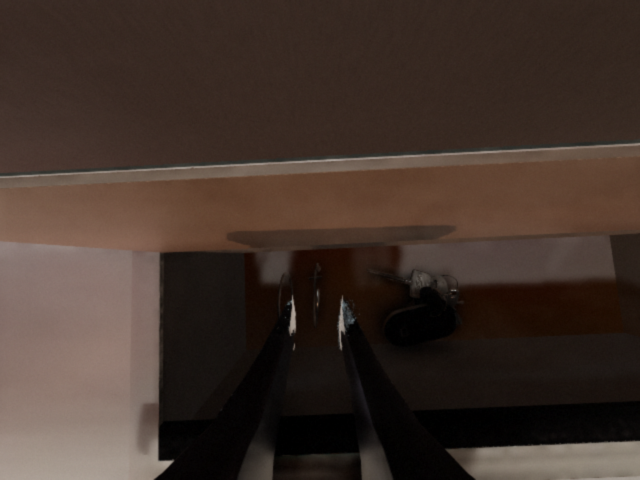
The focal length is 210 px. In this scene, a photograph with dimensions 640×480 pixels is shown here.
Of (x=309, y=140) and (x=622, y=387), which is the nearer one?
(x=309, y=140)

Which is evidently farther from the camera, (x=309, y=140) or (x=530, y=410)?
(x=530, y=410)

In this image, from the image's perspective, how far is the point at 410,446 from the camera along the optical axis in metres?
0.061

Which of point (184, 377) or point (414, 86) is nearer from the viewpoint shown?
point (414, 86)

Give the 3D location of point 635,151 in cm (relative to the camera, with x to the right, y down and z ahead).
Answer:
(3.2, -0.9, 2.1)

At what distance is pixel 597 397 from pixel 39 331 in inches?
11.83

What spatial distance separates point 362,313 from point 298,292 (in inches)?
2.65

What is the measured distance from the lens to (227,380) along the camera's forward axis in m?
0.154

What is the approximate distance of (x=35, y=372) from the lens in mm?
98

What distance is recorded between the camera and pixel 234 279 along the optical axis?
7.28 inches

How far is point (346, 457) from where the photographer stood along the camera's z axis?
3.68 inches

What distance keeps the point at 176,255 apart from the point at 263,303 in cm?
11.2

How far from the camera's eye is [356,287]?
207 millimetres

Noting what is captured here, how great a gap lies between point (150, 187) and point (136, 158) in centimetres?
7.8

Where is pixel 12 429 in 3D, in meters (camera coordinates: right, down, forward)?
(-0.143, 0.088, 0.096)

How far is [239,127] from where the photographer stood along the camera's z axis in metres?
0.062

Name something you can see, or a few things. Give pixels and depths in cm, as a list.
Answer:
- cable hatch lid (450, 206): 3.8 cm

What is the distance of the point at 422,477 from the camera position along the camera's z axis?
52 mm
